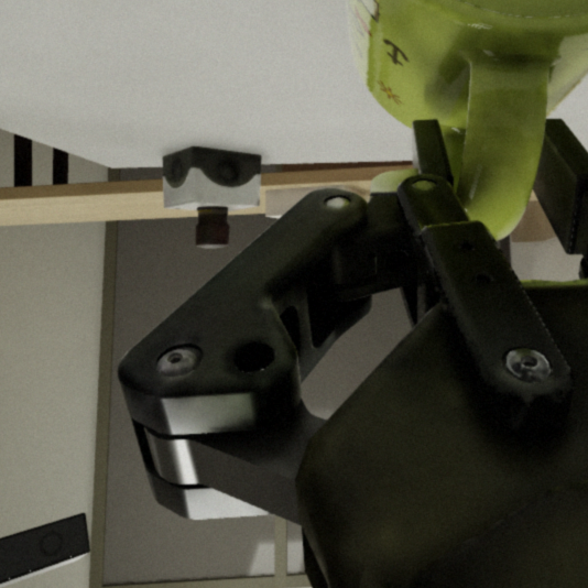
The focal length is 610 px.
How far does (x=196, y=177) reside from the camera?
2.025 ft

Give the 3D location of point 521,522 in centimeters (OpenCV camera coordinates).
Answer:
(1.7, 1.6, 4.7)

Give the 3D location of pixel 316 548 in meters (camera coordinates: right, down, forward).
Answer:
(0.004, 0.027, 0.075)

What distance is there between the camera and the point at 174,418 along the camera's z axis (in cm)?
8.9

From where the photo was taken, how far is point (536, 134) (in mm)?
119

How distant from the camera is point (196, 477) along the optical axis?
9.5cm

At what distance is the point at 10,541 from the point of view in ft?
1.789

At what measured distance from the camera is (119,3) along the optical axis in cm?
28.5

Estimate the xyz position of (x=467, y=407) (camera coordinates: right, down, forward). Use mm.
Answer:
(23, 14, 80)

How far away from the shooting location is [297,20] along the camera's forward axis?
0.966 ft

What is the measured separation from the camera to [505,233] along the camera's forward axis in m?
0.148

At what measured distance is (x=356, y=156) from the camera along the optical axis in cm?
66.4
